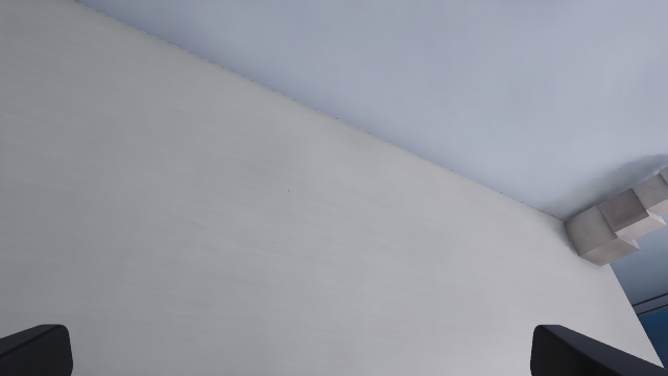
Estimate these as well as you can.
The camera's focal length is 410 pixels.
Pixel (126,295): nearer than 100 millimeters to the end effector's fingertips? True or false?
False
Looking at this frame, how far are the fingertips from pixel (77,291), in mm?
276
In the picture from the camera on the wrist, what's the up/down difference between pixel (135,138) and the gripper's direction line, in mm?
up 15
